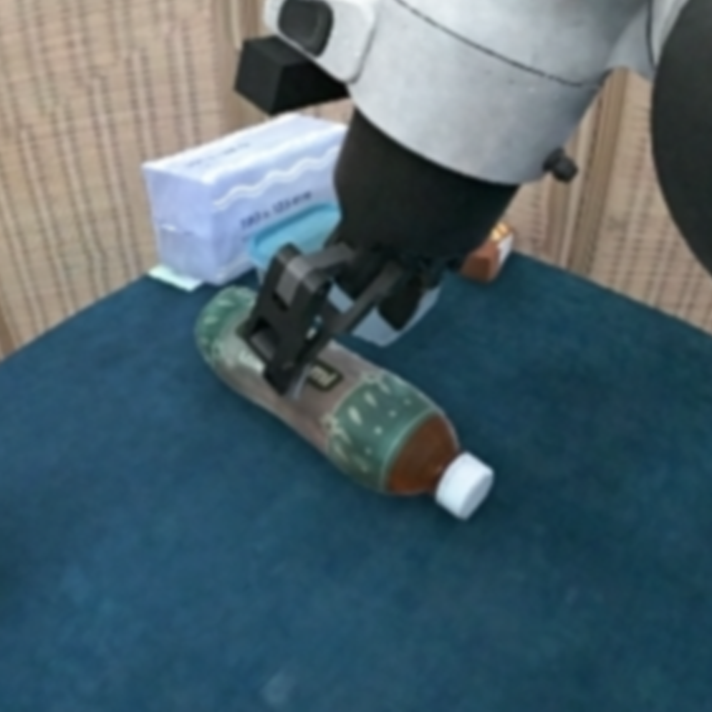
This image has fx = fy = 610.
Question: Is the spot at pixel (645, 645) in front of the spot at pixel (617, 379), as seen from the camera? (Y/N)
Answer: Y

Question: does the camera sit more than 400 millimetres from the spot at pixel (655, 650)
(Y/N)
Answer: N

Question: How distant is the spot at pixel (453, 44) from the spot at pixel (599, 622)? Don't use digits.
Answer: two hundred seventy-eight millimetres

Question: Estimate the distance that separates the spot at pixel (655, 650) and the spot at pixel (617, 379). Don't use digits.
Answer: two hundred twenty-eight millimetres

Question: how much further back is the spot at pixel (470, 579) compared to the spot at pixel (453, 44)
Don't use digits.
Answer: one hundred thirty-five millimetres

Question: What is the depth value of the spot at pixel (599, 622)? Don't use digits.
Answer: two hundred eighty-seven millimetres

